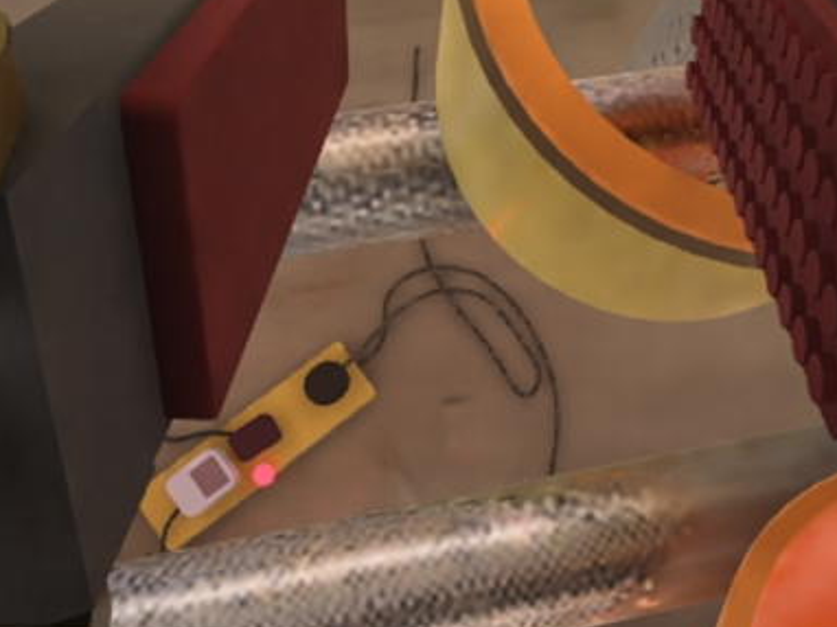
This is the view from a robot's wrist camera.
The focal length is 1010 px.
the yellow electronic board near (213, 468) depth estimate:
756 millimetres
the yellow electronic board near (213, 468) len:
192 millimetres
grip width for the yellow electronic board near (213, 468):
54 millimetres
